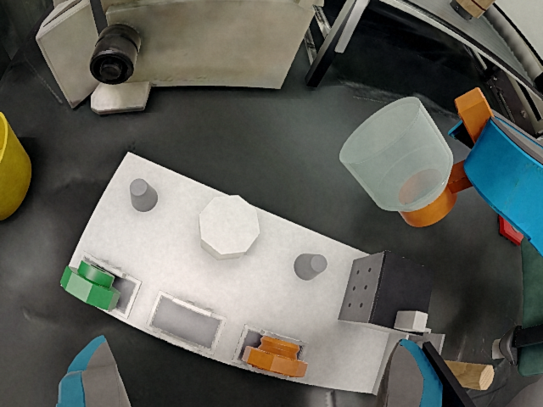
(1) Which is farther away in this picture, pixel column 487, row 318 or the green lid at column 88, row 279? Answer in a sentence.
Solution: Of the two, pixel column 487, row 318 and the green lid at column 88, row 279, the farther is pixel column 487, row 318.
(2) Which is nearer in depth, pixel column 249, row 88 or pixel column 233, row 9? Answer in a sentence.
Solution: The nearer to the camera, of pixel column 249, row 88 and pixel column 233, row 9, is pixel column 233, row 9.
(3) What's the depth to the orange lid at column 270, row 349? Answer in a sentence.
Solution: The orange lid at column 270, row 349 appears at a camera distance of 16.6 centimeters.
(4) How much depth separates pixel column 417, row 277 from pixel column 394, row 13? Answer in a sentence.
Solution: Measured from the camera, pixel column 394, row 13 sits behind pixel column 417, row 277 by 30.6 centimeters.
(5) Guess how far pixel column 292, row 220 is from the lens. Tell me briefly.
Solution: The depth of pixel column 292, row 220 is 24.7 centimeters.
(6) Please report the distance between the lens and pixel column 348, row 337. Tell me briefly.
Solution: Pixel column 348, row 337 is at a depth of 21.4 centimeters.
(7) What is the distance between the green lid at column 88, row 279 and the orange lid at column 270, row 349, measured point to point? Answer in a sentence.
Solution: Between the green lid at column 88, row 279 and the orange lid at column 270, row 349, the distance is 13.3 centimeters.
